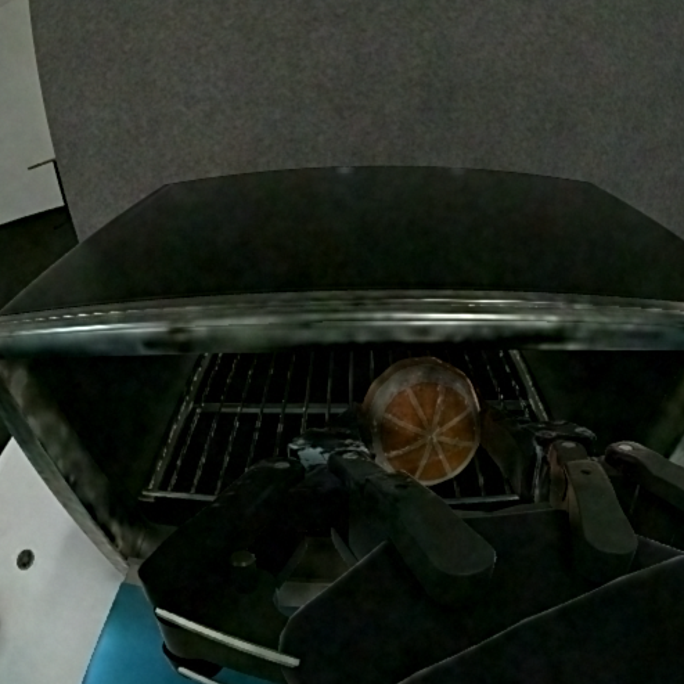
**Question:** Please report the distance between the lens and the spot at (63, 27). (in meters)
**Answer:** Looks like 0.307 meters.

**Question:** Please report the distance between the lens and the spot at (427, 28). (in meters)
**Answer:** Looks like 0.349 meters.

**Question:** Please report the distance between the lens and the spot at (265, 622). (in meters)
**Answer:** Looks like 0.057 meters.

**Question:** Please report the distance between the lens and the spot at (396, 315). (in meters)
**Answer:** Looks like 0.111 meters.

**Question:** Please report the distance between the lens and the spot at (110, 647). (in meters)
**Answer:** Looks like 0.147 meters.

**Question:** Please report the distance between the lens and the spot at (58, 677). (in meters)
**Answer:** Looks like 0.156 meters.

